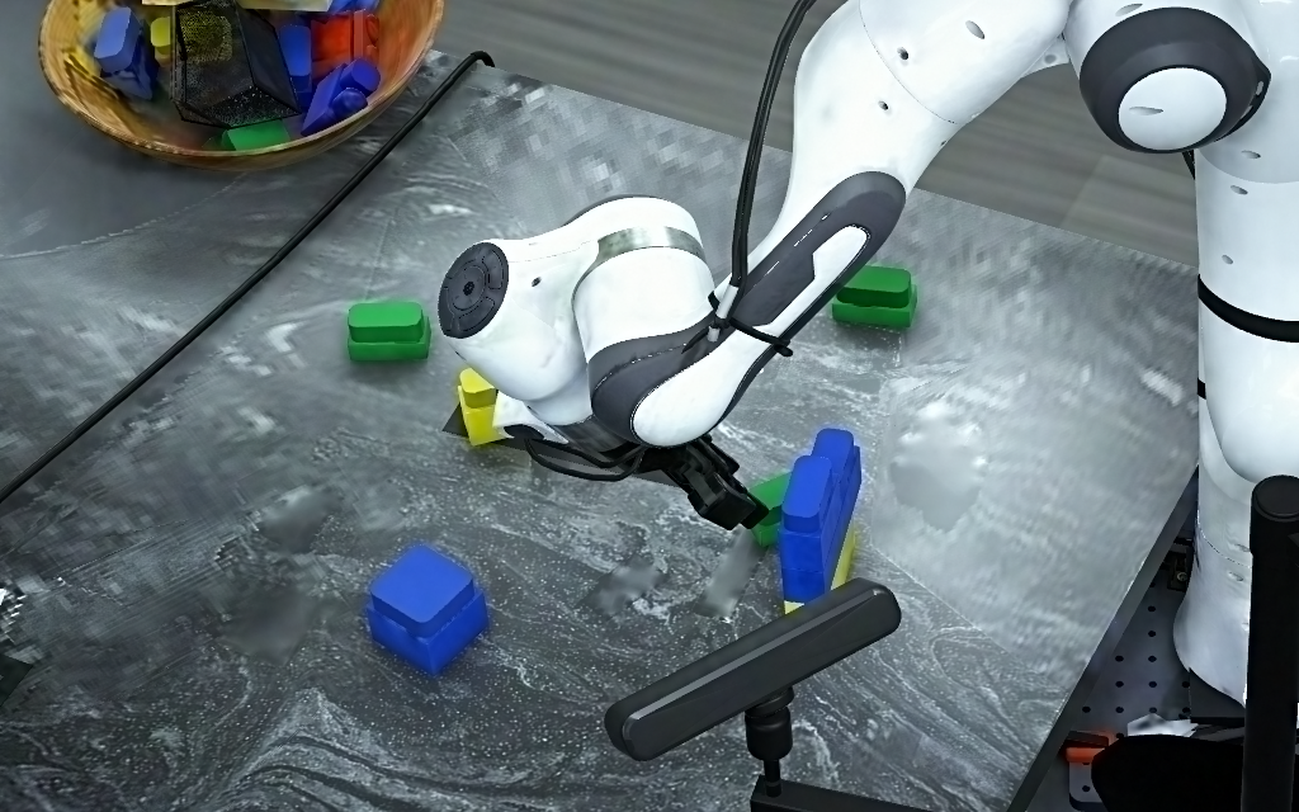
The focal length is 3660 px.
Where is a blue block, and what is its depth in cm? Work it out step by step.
Location: (133, 50)
Edges: (119, 88), (136, 19)
Apparent span = √((136 − 119)² + (88 − 19)²) = 71 px
Actual span ≈ 6.3 cm
Depth = focal length × actual span ÷ apparent span = 3660 × 6.3 ÷ 71 = 324.8 cm
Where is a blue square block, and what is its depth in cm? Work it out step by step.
Location: (433, 612)
Edges: (386, 570), (464, 648)
Apparent span = √((464 − 386)² + (648 − 570)²) = 110 px
Actual span ≈ 8.1 cm
Depth = focal length × actual span ÷ apparent span = 3660 × 8.1 ÷ 110 = 269.5 cm
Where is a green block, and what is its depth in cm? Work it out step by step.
Location: (376, 329)
Edges: (349, 331), (430, 331)
Apparent span = 430 − 349 = 81 px
Actual span ≈ 6.6 cm
Depth = focal length × actual span ÷ apparent span = 3660 × 6.6 ÷ 81 = 298.2 cm
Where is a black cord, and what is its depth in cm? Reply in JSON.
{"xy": [119, 399], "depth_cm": 289.6}
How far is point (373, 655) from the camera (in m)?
2.714
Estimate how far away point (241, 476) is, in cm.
285.1
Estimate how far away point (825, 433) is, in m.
2.698
